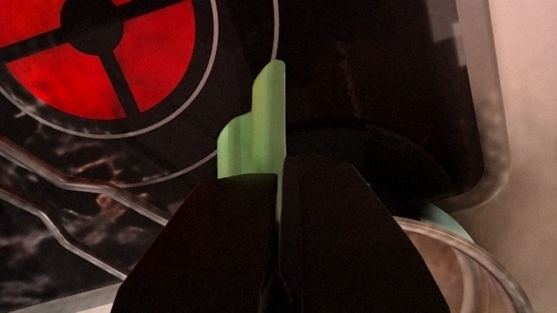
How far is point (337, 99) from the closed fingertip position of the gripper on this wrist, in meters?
0.054

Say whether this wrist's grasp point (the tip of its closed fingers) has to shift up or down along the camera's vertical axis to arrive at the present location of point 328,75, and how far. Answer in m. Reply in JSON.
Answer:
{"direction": "up", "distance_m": 0.032}

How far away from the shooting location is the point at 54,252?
16.2cm

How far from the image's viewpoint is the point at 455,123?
144 millimetres

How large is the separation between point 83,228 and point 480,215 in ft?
0.385

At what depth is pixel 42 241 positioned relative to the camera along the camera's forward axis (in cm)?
16.0

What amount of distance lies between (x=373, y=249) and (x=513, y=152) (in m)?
0.106

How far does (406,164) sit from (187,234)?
0.093 m

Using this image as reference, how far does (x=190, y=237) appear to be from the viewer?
69 mm

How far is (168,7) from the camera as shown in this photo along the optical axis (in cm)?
13.0

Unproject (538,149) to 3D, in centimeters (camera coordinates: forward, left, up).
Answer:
(15.2, -7.3, 0.2)

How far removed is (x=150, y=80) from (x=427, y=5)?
7.1cm

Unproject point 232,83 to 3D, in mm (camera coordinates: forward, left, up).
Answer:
(138, 12, 19)

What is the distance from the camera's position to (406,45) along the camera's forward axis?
13.4cm

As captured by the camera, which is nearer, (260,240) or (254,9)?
(260,240)

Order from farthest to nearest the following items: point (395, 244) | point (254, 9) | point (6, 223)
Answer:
point (6, 223) → point (254, 9) → point (395, 244)

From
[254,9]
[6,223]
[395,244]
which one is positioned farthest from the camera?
[6,223]

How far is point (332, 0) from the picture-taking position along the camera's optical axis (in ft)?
0.424

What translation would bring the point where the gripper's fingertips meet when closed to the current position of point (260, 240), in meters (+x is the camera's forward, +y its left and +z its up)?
(-0.028, 0.003, 0.001)

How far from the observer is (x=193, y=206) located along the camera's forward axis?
7.8cm

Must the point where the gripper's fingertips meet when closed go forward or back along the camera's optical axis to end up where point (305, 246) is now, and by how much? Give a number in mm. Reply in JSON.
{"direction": "back", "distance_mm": 33}

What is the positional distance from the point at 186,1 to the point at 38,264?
0.305 ft

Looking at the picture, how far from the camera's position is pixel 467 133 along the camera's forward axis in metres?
0.145

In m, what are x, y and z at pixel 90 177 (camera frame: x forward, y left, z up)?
(0.151, 0.052, -0.006)

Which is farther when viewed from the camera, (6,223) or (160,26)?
(6,223)

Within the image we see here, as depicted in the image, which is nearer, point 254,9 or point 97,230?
point 254,9
